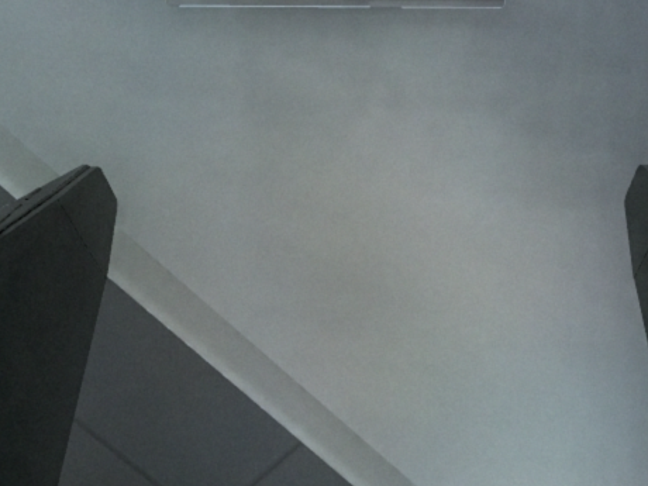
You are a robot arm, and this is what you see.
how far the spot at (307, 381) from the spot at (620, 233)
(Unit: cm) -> 7.8 cm
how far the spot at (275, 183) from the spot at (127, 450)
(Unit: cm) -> 166.7 cm
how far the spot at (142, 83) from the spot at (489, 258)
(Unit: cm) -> 8.3 cm
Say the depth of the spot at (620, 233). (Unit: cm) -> 19.7 cm
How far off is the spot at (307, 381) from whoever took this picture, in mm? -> 216 mm
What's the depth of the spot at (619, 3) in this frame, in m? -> 0.180 m
